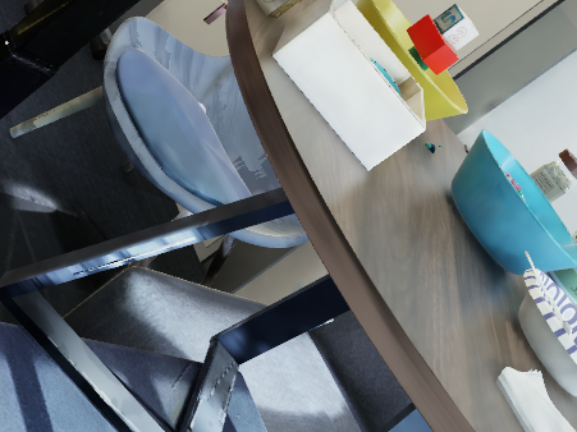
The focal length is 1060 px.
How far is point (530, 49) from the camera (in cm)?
281.0
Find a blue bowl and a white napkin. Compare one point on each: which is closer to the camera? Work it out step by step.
Blue bowl: at (500, 234), depth ≈ 107.5 cm
White napkin: at (532, 393), depth ≈ 84.4 cm
Comparison: 84.4 < 107.5
Closer: white napkin
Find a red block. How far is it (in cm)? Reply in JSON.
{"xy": [426, 41], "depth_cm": 112.2}
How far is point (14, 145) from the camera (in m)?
2.73
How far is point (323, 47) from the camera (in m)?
0.89
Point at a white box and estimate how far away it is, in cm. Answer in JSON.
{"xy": [338, 49], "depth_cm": 88.9}
